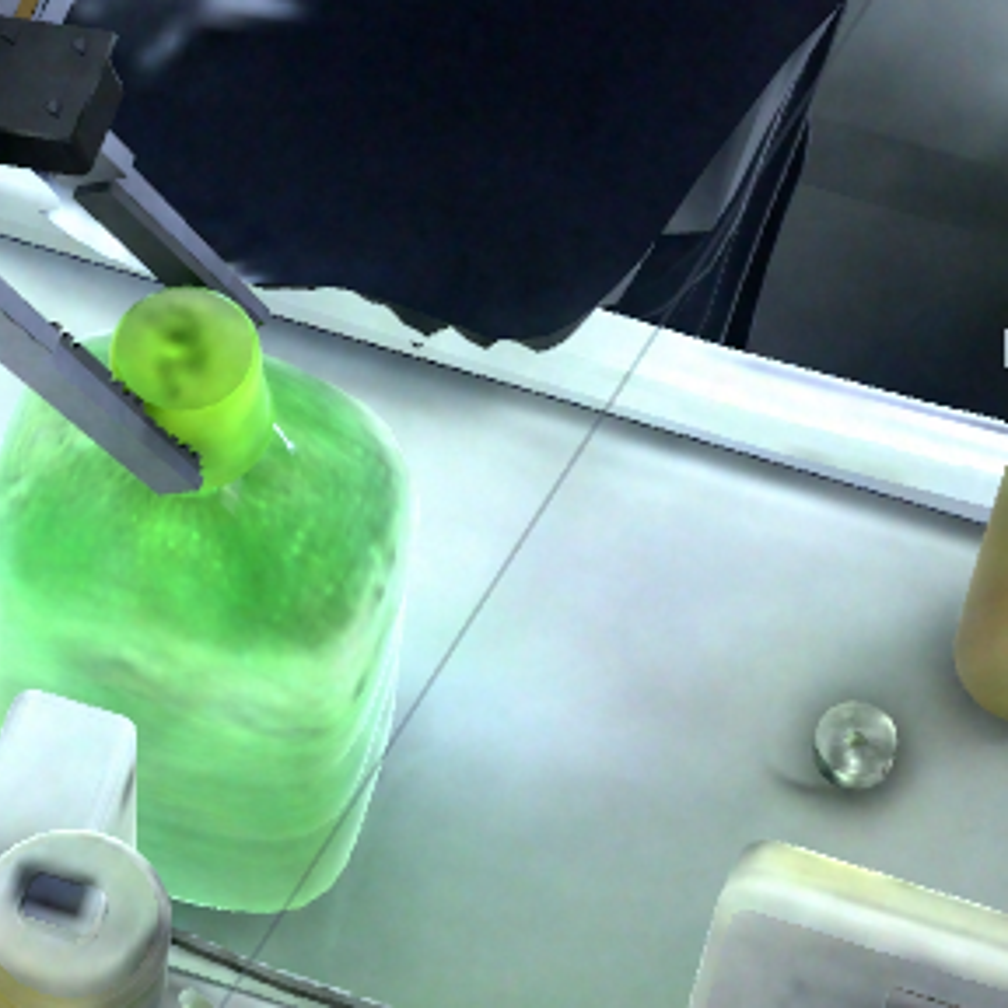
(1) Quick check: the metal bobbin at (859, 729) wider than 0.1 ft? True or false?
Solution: False
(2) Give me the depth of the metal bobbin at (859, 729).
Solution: 5.3 ft
